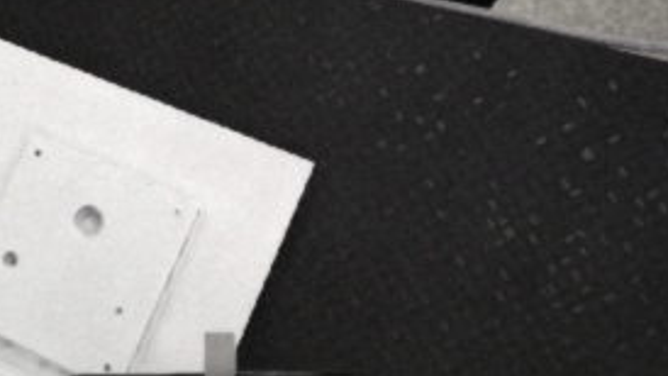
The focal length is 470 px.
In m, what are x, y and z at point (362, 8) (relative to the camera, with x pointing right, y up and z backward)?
(0.008, 0.106, -0.299)

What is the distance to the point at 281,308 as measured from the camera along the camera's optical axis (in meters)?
0.255

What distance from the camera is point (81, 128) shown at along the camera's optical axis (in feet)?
0.816

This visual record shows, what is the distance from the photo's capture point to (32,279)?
0.720ft

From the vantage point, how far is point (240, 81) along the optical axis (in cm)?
27.8

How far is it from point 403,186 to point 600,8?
1194 millimetres

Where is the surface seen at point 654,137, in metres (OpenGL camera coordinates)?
(0.159, 0.024, -0.308)

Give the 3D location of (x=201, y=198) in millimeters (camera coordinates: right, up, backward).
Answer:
(-80, -7, -253)

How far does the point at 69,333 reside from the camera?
0.218m

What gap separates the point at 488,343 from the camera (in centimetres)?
26.9

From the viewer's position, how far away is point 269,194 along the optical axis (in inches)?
10.23

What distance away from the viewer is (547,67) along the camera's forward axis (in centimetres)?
30.8

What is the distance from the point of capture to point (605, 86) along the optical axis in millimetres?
310

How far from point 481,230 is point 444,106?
0.073 m

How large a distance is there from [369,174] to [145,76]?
5.77 inches
